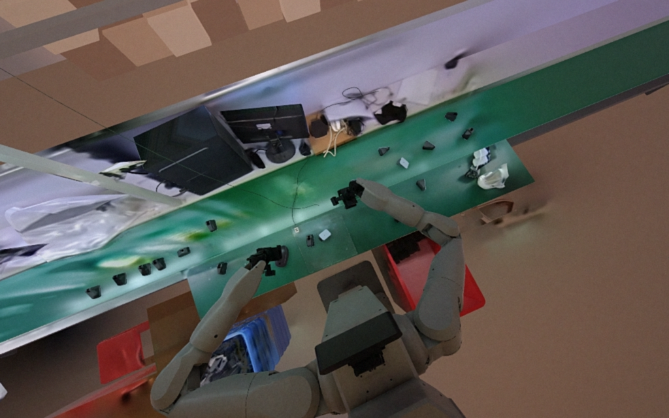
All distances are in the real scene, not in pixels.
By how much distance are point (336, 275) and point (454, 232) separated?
1076 millimetres

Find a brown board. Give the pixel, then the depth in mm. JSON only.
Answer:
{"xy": [335, 121], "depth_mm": 1340}

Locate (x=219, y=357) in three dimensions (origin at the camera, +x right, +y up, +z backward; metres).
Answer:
(-0.669, -0.867, -1.167)

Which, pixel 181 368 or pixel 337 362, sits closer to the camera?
pixel 337 362

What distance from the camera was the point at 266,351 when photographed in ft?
4.296

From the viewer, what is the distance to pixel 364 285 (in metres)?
1.647

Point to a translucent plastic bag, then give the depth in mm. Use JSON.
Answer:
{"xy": [83, 221], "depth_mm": 1174}

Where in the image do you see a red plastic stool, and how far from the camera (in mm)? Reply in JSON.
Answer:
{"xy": [127, 357], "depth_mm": 1367}

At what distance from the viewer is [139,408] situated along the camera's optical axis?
4.423ft

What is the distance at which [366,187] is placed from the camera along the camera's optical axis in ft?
2.988

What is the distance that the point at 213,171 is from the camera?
1.107m

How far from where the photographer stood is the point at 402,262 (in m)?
1.545

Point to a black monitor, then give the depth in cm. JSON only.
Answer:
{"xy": [282, 116], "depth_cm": 106.3}

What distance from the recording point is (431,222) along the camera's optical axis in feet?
2.788

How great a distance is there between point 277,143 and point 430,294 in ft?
3.662

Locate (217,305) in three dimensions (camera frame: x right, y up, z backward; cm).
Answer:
(-41.8, -34.6, -71.3)

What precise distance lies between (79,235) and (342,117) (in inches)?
68.89

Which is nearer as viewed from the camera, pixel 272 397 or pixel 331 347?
pixel 331 347

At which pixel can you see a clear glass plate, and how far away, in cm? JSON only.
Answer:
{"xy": [320, 255], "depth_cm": 116.1}

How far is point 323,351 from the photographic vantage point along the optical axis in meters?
0.392

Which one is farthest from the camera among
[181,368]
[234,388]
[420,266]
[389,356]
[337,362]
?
[420,266]

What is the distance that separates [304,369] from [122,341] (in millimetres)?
1683

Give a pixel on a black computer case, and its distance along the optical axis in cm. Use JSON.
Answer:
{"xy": [219, 158], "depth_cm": 104.2}
